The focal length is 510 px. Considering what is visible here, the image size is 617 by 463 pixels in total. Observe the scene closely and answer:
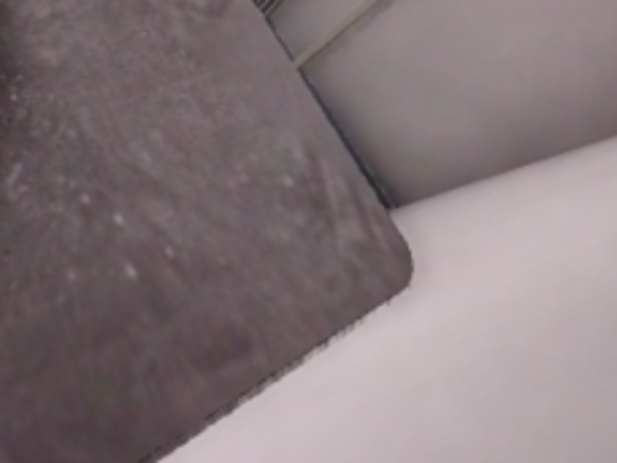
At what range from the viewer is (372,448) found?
1.695 ft

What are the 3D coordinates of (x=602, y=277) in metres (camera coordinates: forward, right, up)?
(0.687, 0.250, -0.029)

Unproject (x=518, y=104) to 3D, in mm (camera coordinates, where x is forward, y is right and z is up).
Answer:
(1491, 435, 324)

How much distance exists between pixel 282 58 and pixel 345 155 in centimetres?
19.2

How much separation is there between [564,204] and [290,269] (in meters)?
0.459

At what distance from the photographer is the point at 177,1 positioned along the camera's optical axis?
0.812 meters

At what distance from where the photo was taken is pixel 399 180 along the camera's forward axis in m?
1.818

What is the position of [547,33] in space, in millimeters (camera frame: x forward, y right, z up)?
(1371, 465, 451)

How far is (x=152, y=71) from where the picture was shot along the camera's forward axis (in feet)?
2.474

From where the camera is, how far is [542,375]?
0.538 metres

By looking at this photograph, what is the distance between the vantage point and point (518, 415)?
0.493m

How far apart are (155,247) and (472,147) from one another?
112.0 cm

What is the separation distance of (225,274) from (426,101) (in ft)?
3.460

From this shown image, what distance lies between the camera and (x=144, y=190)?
703 mm

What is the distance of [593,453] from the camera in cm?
42.7

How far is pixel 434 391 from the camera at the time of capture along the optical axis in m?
0.576
